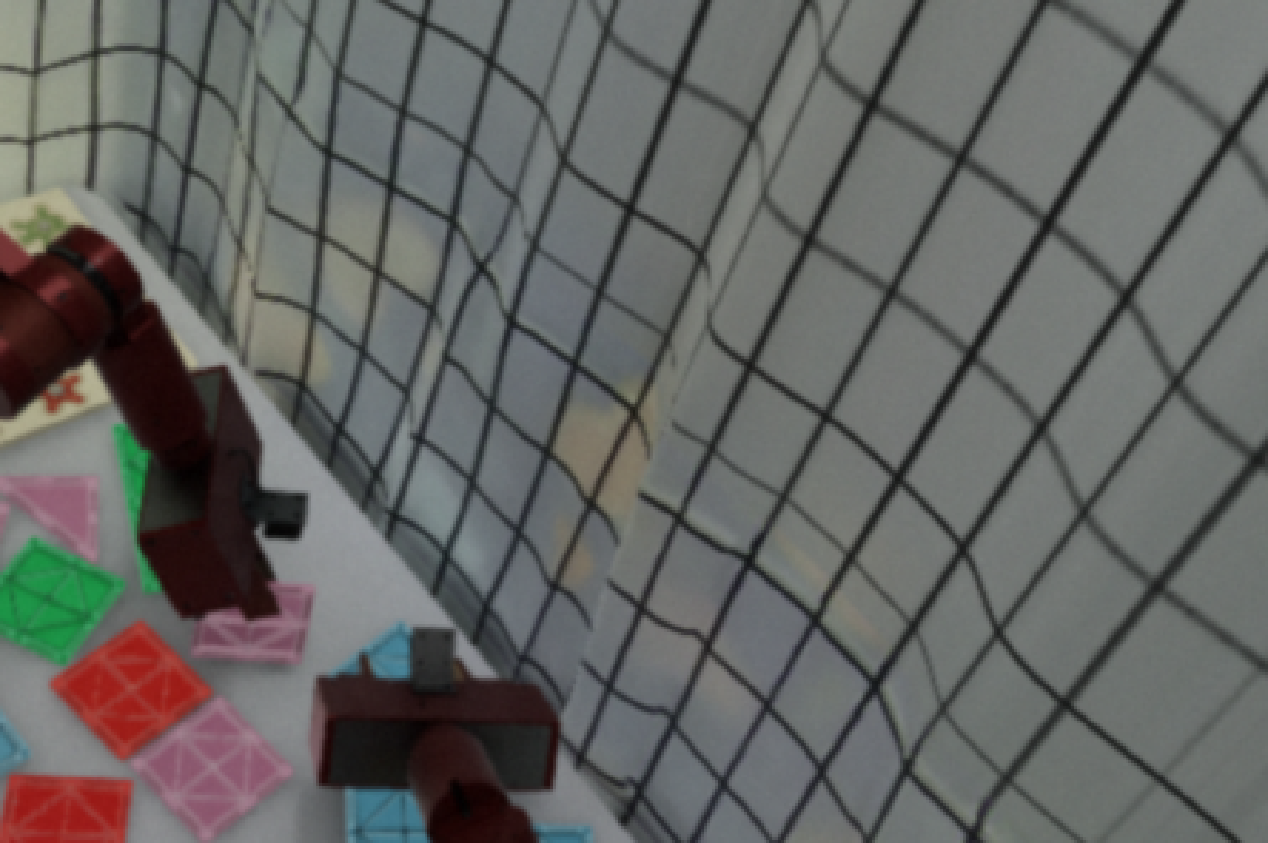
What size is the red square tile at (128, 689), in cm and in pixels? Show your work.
Physical span: about 7.4 cm
Edges: (84, 723), (176, 654)
Span in pixels = sqrt((176 - 84)^2 + (723 - 654)^2) = 115 px
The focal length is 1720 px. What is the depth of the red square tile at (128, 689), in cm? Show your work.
Depth = focal length * physical span / span in pixels = 1720 * 7.4 / 115 = 110.7 cm
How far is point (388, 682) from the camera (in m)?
1.081
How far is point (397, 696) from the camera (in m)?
1.056
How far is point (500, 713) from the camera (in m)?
1.048
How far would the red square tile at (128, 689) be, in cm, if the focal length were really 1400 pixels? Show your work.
Depth = focal length * physical span / span in pixels = 1400 * 7.4 / 115 = 90.1 cm
